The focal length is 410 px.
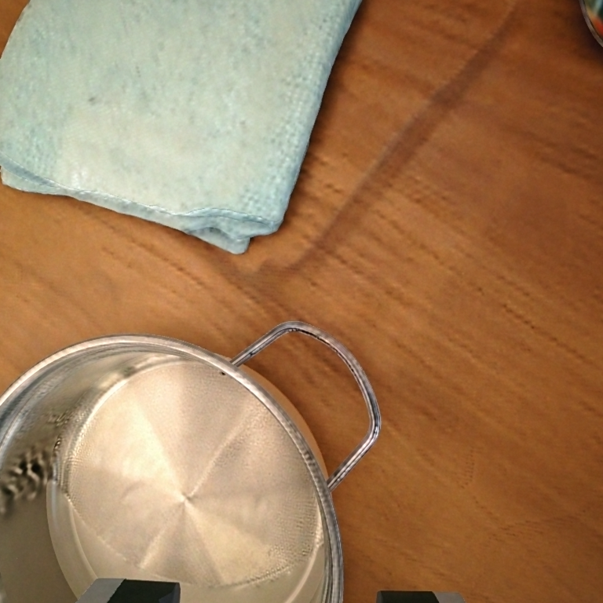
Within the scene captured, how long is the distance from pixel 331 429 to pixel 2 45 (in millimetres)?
177

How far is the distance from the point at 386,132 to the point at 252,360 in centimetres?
7.8

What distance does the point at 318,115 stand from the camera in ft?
0.407

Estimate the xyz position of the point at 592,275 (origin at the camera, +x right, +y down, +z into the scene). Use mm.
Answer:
(76, -7, 107)

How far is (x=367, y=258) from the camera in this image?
11.9 centimetres

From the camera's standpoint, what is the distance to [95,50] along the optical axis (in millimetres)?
132

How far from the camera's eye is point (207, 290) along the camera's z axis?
0.128 metres

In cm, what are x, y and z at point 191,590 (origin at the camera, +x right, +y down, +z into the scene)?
(-3.3, 8.6, 12.2)

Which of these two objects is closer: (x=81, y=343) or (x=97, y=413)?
(x=81, y=343)

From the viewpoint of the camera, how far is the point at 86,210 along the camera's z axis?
0.138 m

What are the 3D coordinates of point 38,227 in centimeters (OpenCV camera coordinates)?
(-9.0, -2.5, 14.1)

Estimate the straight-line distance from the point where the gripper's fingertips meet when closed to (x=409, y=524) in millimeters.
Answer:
49

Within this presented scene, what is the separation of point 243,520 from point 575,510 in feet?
0.291

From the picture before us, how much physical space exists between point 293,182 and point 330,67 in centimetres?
3.4

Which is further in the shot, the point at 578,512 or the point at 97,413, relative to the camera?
the point at 97,413

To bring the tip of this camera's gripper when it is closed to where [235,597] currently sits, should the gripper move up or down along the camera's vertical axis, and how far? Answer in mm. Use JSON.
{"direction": "down", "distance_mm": 25}

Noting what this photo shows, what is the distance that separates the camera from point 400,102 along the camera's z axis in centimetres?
11.9

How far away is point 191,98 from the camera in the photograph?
0.124 meters

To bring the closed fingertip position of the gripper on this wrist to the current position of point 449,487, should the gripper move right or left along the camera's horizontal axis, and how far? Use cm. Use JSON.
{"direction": "right", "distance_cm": 4.5}

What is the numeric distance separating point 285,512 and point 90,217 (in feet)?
0.367

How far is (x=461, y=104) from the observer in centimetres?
11.6

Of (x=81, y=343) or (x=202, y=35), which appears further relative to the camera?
(x=202, y=35)

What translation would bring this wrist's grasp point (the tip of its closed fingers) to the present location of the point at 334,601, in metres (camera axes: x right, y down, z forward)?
(0.011, 0.002, 0.007)

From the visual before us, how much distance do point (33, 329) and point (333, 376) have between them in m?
0.103

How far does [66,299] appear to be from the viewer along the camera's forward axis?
138 millimetres
